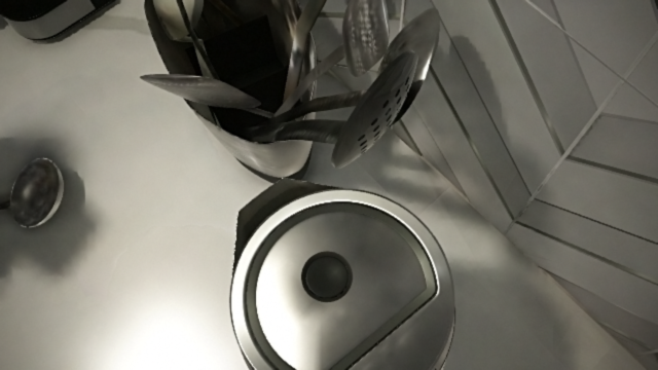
(1) Order the grey utensil near column 195, row 91 and the slotted spoon near column 402, row 74 by distance to the camera: which is closest?
Solution: slotted spoon
(2) What's the camera's distance to the metal ladle near column 26, row 206 (millimeters)? Number only.
Solution: 624
(3) What's the distance to the metallic utensil near column 357, row 43 from the camera position (millimeters)? Number only.
Solution: 410
(4) How far off is the surface at column 37, row 258 from whoever took this picture (millimeters)? Number only.
Solution: 607
(5) Guess how far the surface at column 288, row 355 is from the lens. Answer in millimeters. Number only.
Solution: 335
